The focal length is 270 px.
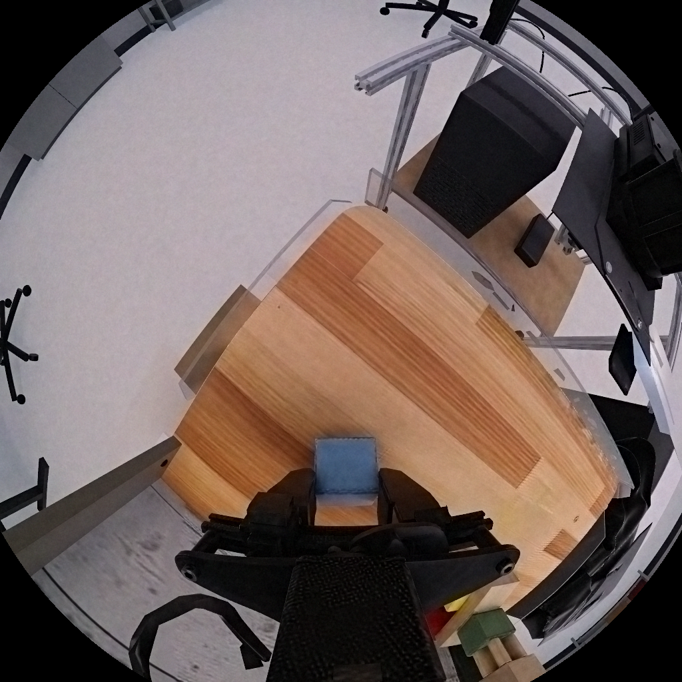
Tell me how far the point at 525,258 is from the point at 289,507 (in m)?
0.653

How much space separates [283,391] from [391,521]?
0.093 metres

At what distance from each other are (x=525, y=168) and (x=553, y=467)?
363 mm

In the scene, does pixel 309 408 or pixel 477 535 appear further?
pixel 309 408

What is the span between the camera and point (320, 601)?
36 mm

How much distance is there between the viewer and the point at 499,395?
0.149 meters

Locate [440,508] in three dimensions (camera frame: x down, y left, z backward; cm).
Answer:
(5.2, -3.1, -6.9)

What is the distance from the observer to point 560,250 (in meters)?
0.512

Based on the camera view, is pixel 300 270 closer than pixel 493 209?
Yes

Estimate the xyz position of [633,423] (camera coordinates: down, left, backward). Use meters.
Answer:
(0.140, -0.499, -0.244)

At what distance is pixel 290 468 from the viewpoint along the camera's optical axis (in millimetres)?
150

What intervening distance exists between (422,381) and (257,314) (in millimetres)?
103

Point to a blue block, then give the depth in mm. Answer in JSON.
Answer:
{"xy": [342, 486], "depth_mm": 107}

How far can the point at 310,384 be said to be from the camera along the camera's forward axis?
0.490 feet

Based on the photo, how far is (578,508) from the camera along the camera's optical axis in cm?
14.9

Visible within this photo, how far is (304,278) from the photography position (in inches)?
5.86

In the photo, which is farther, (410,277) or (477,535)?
(410,277)

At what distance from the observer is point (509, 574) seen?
0.116 meters
